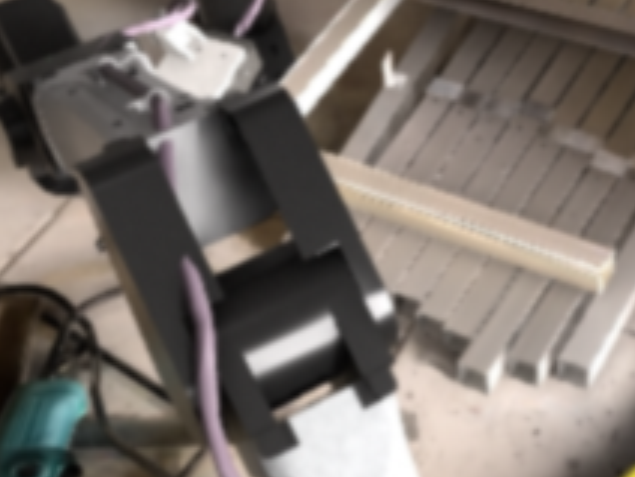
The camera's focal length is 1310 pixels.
> The point at (232, 46) or the point at (106, 127): which one is farther away from the camera?
the point at (232, 46)
> The point at (627, 424) or the point at (474, 112): which one is farther away from the camera?
the point at (474, 112)
> The point at (265, 133) or the silver metal bar at (483, 361): which one is farther away from the camera?
the silver metal bar at (483, 361)
> The point at (145, 247) or the point at (399, 364): which one is farther away from the camera?
the point at (399, 364)
